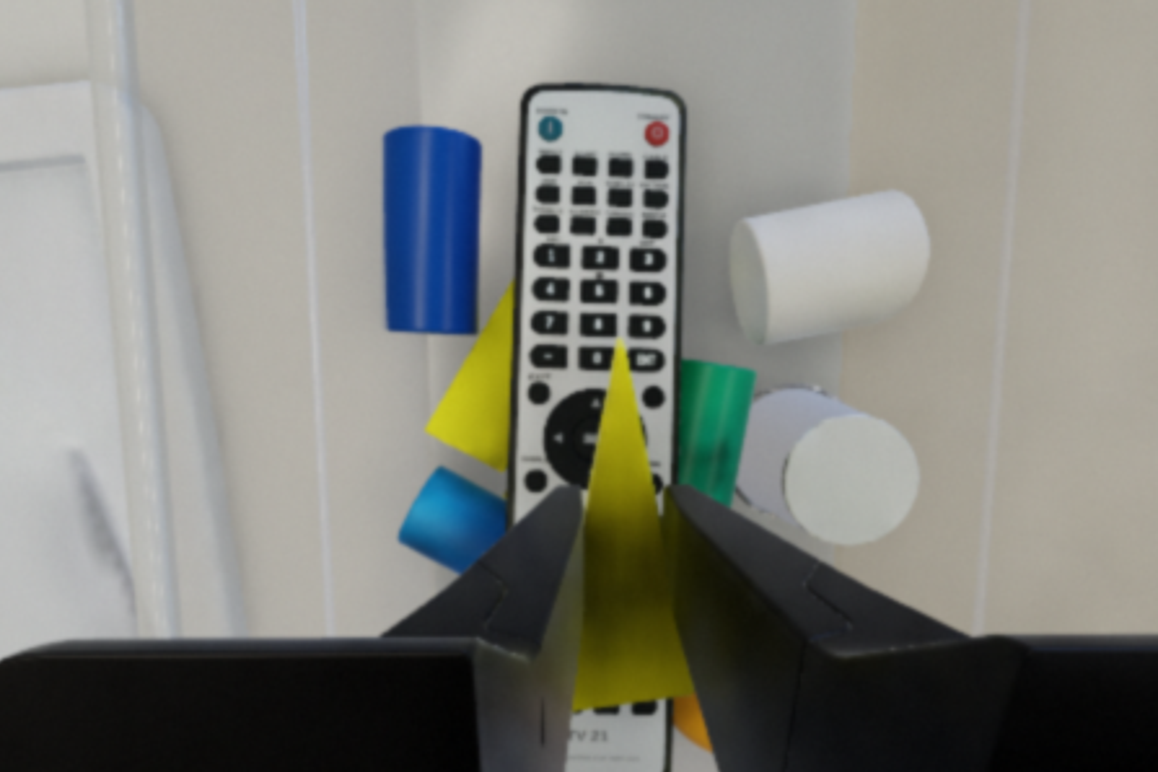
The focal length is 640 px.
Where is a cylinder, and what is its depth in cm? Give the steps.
Location: (444, 296)
Endpoints: (432, 126), (432, 333)
Apparent span = 333 - 126 = 207 px
Real span ≈ 5.9 cm
Distance = focal length * real span / apparent span = 640 * 5.9 / 207 = 18.2 cm
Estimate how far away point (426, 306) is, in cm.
19.3
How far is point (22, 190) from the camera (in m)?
0.22
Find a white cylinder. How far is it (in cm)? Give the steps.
Location: (863, 462)
Endpoints: (798, 527), (852, 408)
Apparent span = sqrt((852 - 798)^2 + (527 - 408)^2) = 131 px
Real span ≈ 3.6 cm
Distance = focal length * real span / apparent span = 640 * 3.6 / 131 = 17.6 cm
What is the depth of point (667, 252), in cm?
18.8
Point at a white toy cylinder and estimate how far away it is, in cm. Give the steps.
Location: (853, 268)
Endpoints: (818, 205), (843, 329)
Apparent span = sqrt((843 - 818)^2 + (329 - 205)^2) = 126 px
Real span ≈ 3.7 cm
Distance = focal length * real span / apparent span = 640 * 3.7 / 126 = 18.8 cm
